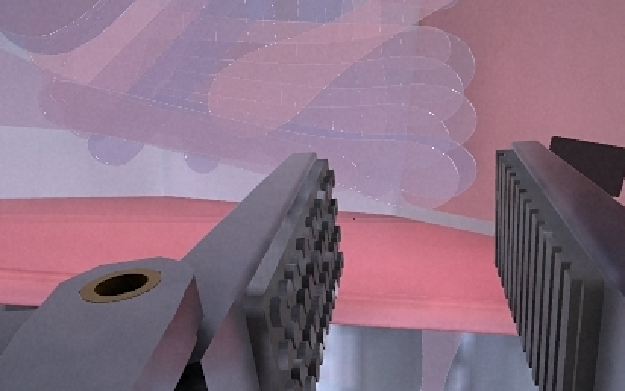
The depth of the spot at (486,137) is 0.199 m.
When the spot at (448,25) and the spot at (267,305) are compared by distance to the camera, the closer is the spot at (267,305).
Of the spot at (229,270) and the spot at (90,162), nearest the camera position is the spot at (229,270).
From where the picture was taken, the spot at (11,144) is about 0.208 m away.
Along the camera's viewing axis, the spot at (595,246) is 0.056 m out.
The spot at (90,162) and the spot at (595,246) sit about 0.189 m from each other.
